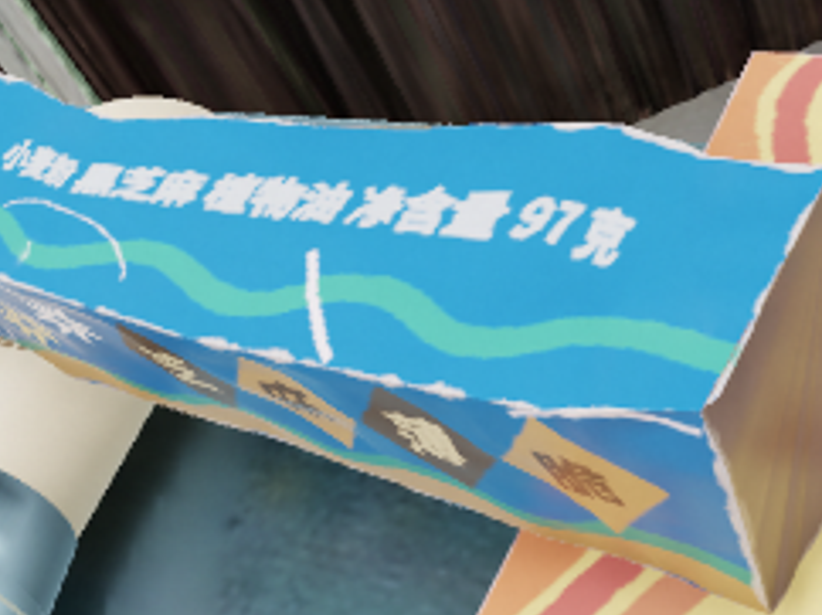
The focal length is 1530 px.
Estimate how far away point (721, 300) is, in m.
0.218
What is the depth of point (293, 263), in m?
0.271
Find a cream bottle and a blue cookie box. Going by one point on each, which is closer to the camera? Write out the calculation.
Cream bottle: at (35, 416), depth ≈ 34.7 cm
Blue cookie box: at (382, 297), depth ≈ 25.4 cm
Comparison: 25.4 < 34.7
Closer to the camera: blue cookie box
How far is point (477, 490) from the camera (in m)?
0.263
